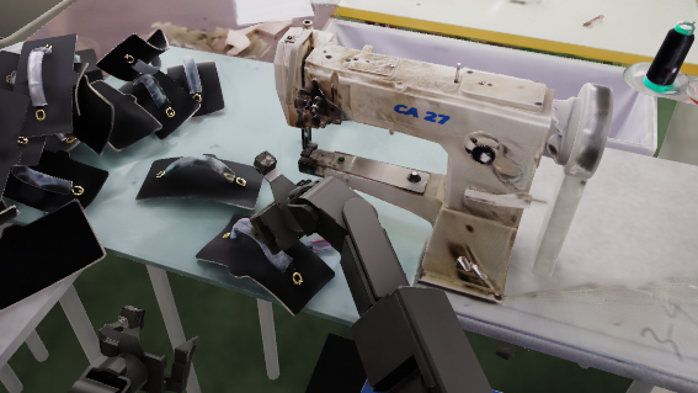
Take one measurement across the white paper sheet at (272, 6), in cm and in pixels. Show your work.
Physical size ≈ 23.6 cm
Edge pixels: (236, 10), (309, 2)
Size in pixels = √((309 − 236)² + (10 − 2)²) = 73 px
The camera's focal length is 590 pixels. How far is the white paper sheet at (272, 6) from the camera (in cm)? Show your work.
Depth = focal length × physical size ÷ size in pixels = 590 × 23.6 ÷ 73 = 190.7 cm
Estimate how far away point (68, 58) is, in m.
1.29
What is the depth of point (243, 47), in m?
1.68
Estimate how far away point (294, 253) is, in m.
1.06
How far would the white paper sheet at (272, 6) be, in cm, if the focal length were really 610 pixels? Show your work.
Depth = focal length × physical size ÷ size in pixels = 610 × 23.6 ÷ 73 = 197.2 cm
